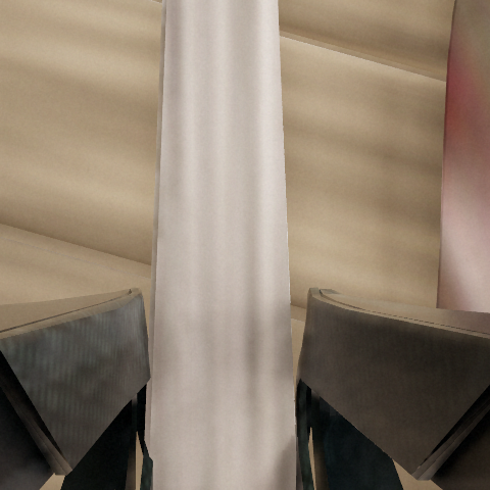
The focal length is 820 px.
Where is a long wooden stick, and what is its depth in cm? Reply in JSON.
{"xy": [233, 127], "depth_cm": 8.3}
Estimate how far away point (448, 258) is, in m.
0.115
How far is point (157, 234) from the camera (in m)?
0.083
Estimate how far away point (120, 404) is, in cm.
6.5
